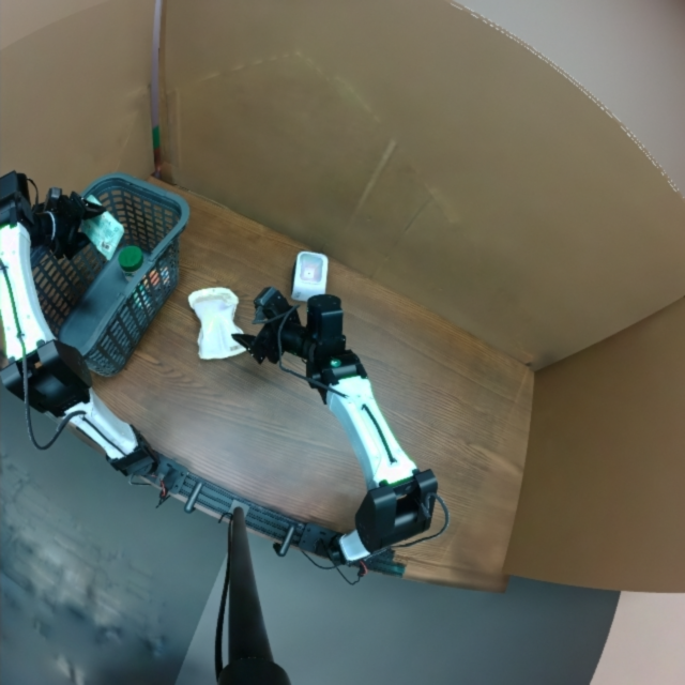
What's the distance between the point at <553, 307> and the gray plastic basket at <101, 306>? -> 126.3 centimeters
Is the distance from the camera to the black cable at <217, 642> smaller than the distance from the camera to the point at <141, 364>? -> yep
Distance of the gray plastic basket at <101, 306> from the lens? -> 74.5 centimeters
